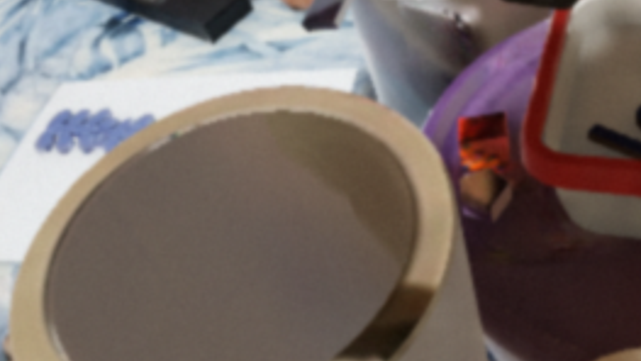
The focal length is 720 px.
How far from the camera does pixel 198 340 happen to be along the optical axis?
0.738ft

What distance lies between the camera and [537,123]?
0.211m

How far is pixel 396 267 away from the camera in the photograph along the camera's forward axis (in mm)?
217

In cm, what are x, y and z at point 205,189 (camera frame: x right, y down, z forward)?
(-3.1, 0.2, 20.3)

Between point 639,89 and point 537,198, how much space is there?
50mm

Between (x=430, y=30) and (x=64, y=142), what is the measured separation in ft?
0.807

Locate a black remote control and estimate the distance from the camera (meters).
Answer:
[186, 15], 0.496 meters

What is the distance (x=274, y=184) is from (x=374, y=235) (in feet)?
0.108

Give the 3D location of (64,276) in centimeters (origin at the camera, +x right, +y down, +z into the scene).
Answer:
(-5.8, 2.2, 16.9)

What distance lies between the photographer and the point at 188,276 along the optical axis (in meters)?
0.214

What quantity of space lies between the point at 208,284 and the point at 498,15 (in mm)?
173

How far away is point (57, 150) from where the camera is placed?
44.4 cm

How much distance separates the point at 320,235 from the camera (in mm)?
223

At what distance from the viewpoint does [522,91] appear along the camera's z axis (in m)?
0.284

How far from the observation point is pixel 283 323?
0.252 meters
